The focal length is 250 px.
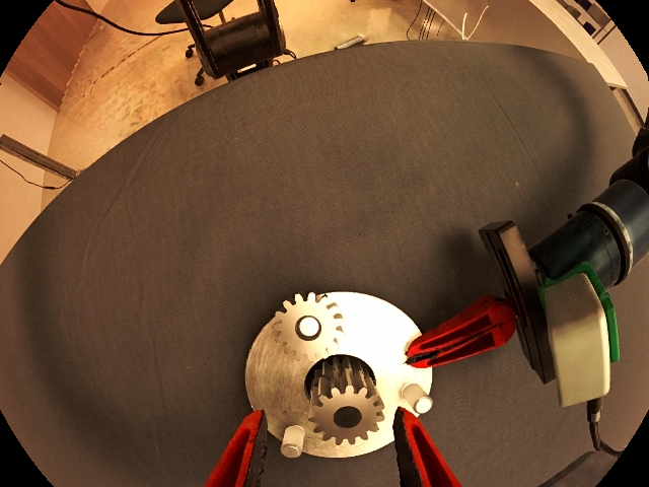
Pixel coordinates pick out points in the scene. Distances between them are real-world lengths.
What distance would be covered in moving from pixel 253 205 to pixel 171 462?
26.9cm

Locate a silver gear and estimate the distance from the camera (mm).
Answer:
[328,319], 139 mm

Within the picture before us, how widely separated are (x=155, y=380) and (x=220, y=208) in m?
0.16

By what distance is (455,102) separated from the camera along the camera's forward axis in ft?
0.65

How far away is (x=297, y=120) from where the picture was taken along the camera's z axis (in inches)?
7.61

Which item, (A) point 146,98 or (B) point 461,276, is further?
(A) point 146,98

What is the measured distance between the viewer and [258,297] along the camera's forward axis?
0.570 feet

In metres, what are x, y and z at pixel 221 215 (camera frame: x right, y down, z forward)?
(-0.080, -0.022, 0.182)

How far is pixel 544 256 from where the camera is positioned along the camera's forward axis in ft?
0.35

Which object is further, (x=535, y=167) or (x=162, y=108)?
(x=162, y=108)

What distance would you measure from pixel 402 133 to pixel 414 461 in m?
0.22

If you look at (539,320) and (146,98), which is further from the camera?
(146,98)

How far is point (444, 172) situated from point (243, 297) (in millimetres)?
187

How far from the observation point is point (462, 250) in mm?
178

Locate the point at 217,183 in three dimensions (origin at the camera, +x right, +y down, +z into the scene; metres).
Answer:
(-0.086, -0.049, 0.186)

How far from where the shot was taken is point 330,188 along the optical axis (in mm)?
185

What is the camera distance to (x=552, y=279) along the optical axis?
3.81 inches

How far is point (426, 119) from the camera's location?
194 millimetres
